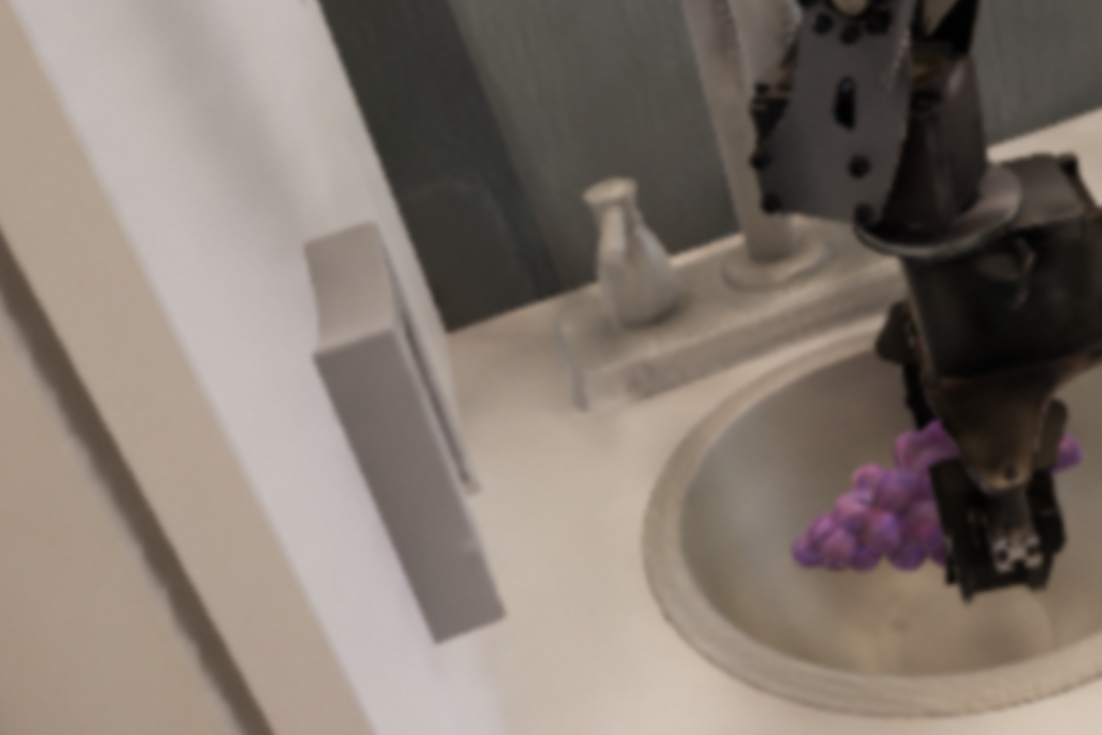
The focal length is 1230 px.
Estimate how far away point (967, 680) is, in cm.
27.1
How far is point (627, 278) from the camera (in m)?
0.411
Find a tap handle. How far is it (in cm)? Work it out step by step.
Location: (634, 302)
Endpoints: (618, 178), (648, 328)
Span in pixels = sqrt((648 - 618)**2 + (328 - 178)**2) = 153 px
Actual span ~ 5.2 cm
Depth = focal length * actual span / span in pixels = 1230 * 5.2 / 153 = 41.8 cm
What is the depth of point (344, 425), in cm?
21.8
